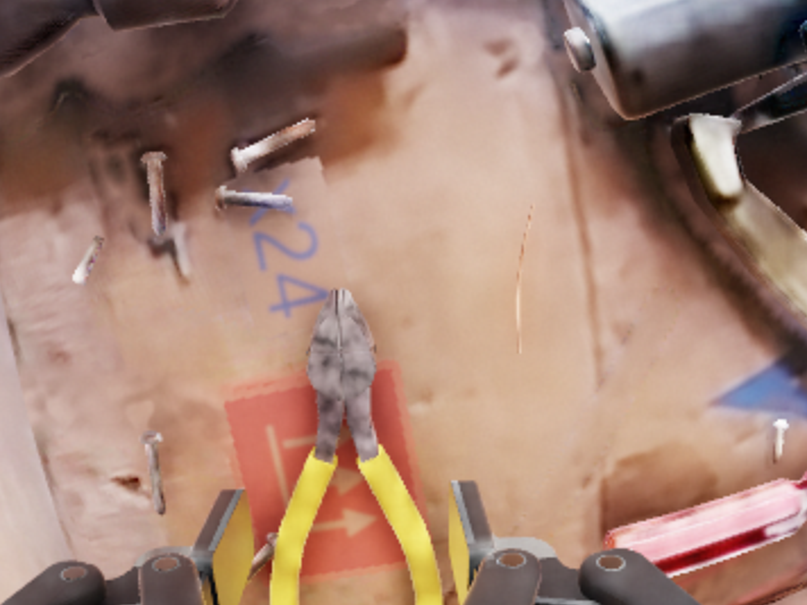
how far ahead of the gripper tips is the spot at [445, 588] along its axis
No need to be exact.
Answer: ~1 cm
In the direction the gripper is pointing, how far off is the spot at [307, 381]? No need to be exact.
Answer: ~1 cm
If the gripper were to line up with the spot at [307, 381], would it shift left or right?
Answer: left
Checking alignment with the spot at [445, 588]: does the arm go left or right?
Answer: right
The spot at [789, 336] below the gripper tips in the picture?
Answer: no
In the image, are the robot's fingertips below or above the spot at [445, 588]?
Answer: above
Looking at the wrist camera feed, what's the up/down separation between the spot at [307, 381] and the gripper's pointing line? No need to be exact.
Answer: up: 3 cm
